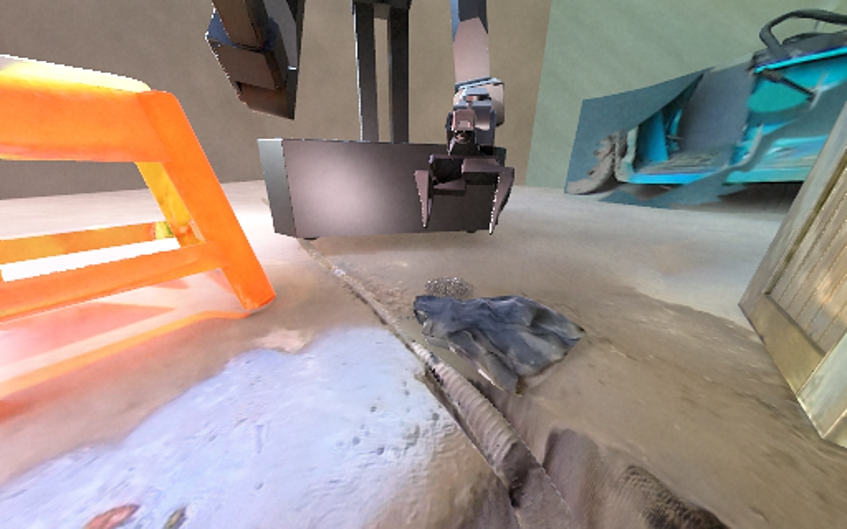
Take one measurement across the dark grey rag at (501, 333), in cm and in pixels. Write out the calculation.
Physical size: about 16.5 cm
Opposite edges: (442, 296), (555, 367)
Size in the image = sqrt((555 - 442)^2 + (367 - 296)^2) = 133 px
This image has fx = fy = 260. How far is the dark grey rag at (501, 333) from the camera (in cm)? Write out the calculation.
Depth = focal length * physical size / size in the image = 260 * 16.5 / 133 = 32.3 cm
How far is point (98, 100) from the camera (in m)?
0.260
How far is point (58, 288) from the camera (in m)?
0.245
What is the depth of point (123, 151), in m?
0.275
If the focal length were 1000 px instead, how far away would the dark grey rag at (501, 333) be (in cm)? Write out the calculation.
Depth = focal length * physical size / size in the image = 1000 * 16.5 / 133 = 124.1 cm
